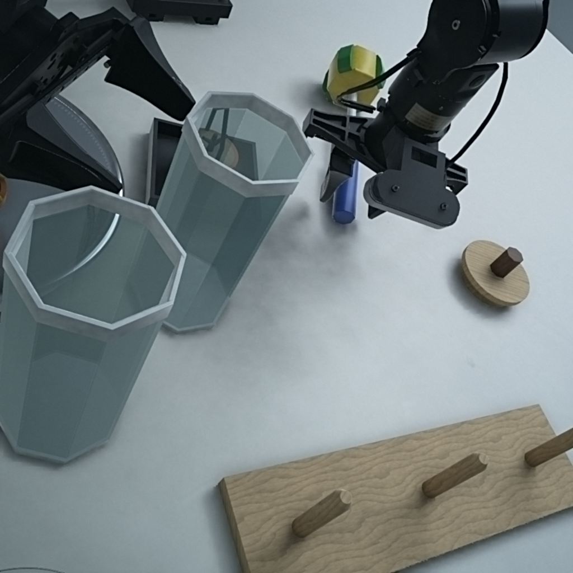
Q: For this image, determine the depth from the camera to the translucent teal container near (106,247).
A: Estimated at 35.2 cm.
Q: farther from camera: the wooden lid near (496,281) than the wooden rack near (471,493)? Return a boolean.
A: true
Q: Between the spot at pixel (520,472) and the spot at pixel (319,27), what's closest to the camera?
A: The spot at pixel (520,472) is nearer the lens.
